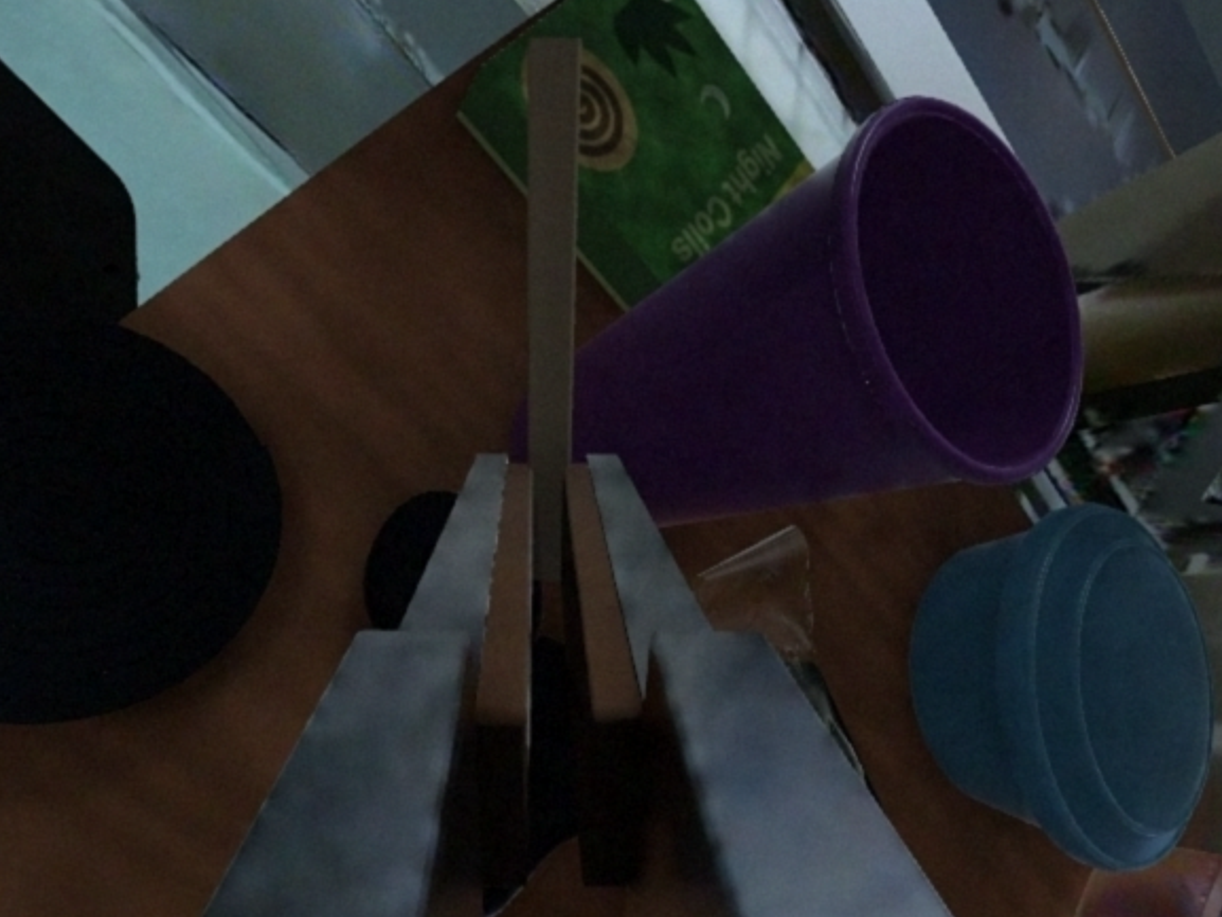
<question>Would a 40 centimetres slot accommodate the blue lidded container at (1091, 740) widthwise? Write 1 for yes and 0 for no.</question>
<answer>1</answer>
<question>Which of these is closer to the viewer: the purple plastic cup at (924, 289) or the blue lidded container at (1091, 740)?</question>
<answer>It looks like the purple plastic cup is nearer.</answer>
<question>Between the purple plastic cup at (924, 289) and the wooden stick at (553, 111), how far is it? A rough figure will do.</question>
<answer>Close to 18 centimetres.</answer>
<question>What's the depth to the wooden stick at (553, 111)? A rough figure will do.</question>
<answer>I'd estimate 6 centimetres.</answer>
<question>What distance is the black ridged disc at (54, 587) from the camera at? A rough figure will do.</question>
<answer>Looks like 19 centimetres.</answer>
